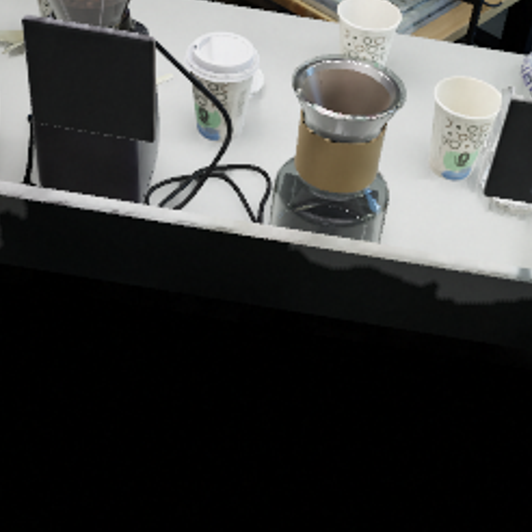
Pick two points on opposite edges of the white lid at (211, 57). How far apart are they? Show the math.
Real size ≈ 8.9 cm
Edge pixels: (184, 57), (257, 57)
Size in pixels = 257 - 184 = 73 px
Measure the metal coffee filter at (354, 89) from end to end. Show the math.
Real size ≈ 10.8 cm
Edge pixels: (294, 79), (401, 97)
Size in pixels = √((401 - 294)² + (97 - 79)²) = 109 px
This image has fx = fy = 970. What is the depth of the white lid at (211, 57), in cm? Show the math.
Distance = focal length × real size / size in pixels = 970 × 8.9 / 73 = 118.3 cm
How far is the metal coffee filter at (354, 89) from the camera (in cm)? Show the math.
Distance = focal length × real size / size in pixels = 970 × 10.8 / 109 = 96.1 cm
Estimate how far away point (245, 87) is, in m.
1.20
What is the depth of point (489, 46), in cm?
291.9
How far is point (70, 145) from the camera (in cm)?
105.1
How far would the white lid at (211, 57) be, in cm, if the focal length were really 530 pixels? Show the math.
Distance = focal length × real size / size in pixels = 530 × 8.9 / 73 = 64.6 cm
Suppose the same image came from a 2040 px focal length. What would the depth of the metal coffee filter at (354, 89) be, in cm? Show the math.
Distance = focal length × real size / size in pixels = 2040 × 10.8 / 109 = 202.1 cm
